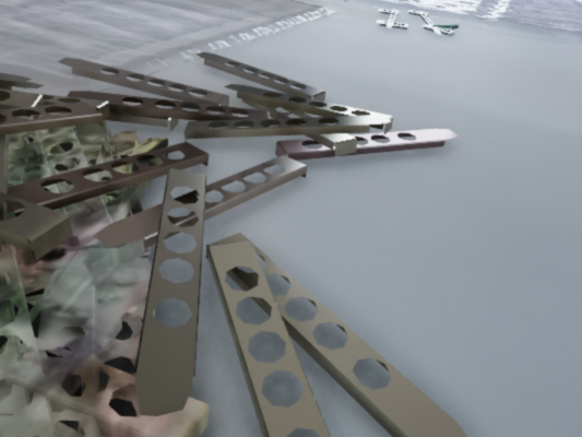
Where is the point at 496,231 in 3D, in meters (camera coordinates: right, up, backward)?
(0.101, -0.006, -0.242)

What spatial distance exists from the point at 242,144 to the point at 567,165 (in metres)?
0.206

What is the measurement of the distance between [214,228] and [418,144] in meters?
0.147

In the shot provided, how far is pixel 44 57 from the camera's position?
1.222 feet

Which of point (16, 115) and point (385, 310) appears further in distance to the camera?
point (16, 115)

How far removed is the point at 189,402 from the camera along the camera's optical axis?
13.6cm

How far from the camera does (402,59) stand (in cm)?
48.5

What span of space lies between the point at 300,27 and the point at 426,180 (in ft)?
1.110

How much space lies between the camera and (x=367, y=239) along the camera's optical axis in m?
0.226

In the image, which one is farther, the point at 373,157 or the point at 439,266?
the point at 373,157

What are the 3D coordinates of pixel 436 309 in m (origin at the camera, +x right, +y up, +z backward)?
(0.057, -0.035, -0.191)

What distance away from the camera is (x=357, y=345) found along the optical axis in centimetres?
16.4

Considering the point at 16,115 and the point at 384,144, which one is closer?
the point at 16,115

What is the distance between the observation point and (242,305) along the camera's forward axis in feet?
0.602

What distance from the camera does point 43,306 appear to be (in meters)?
0.162

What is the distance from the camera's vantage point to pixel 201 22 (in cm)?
51.0

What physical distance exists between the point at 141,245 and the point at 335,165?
0.430ft

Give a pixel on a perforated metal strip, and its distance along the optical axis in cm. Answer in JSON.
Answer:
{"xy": [168, 361], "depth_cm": 14.4}
